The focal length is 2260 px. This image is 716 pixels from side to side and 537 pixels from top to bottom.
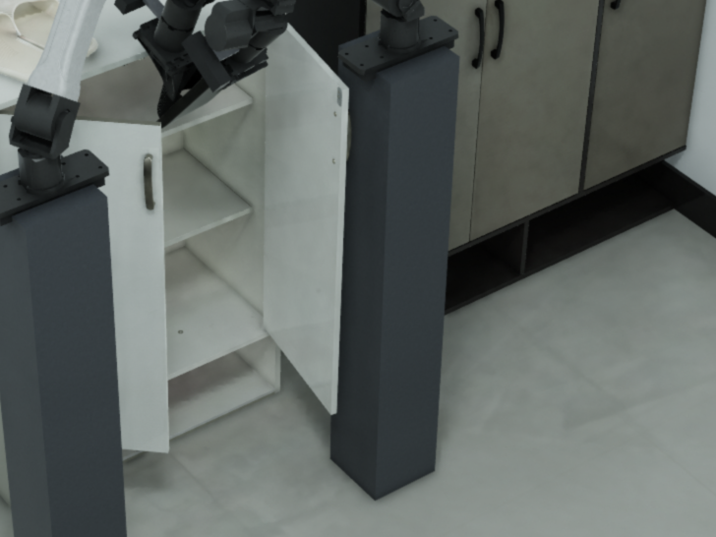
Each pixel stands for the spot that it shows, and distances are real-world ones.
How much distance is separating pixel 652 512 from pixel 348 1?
108.4 cm

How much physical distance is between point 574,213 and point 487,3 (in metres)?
0.799

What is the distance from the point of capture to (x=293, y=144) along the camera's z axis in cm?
390.8

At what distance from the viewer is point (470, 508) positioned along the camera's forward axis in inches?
163.23

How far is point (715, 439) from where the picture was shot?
431.4 centimetres

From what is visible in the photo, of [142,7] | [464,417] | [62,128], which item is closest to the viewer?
[62,128]

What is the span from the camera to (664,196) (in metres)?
4.909

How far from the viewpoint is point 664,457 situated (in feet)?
14.005

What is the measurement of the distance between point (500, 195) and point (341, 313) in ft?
2.067

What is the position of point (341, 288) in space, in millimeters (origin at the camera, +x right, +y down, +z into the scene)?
(-29, 35, 3966)

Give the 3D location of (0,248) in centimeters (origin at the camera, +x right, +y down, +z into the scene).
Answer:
(-53.7, -3.0, 337.9)

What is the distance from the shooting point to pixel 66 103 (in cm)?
326.7

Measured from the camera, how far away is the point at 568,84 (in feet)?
14.608

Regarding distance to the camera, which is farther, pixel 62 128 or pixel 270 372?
pixel 270 372

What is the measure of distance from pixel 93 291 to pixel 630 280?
1.597m

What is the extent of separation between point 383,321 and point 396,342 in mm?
72

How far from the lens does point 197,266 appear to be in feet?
14.533

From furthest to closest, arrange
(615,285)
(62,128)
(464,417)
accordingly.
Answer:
1. (615,285)
2. (464,417)
3. (62,128)

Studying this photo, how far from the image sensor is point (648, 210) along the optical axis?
486.7cm

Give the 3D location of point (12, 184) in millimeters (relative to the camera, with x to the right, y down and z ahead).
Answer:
(-512, -125, 3330)

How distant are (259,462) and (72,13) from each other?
1.242 metres

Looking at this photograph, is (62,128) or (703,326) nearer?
(62,128)
